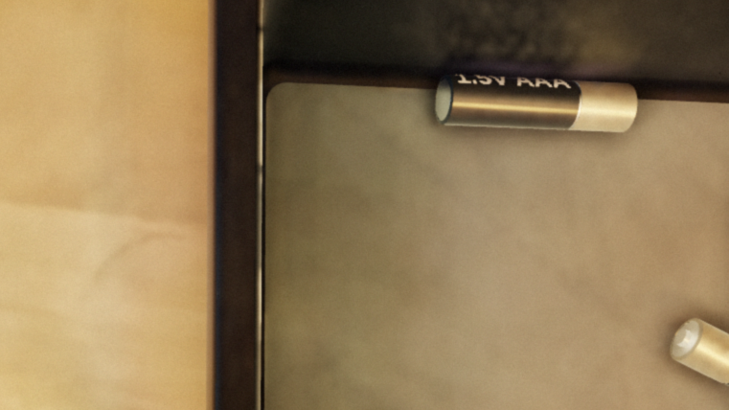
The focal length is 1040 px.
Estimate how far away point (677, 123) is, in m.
0.235
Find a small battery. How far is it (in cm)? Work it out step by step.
Position in the image: (463, 102)
Edge pixels: (434, 99), (636, 107)
Span in the image = sqrt((636 - 434)**2 + (107 - 99)**2) = 202 px
Physical span ~ 4.3 cm
Distance from the camera = focal length * physical span / span in the image = 1040 * 4.3 / 202 = 22.1 cm
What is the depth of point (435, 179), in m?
0.225
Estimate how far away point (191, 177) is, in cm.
21.8
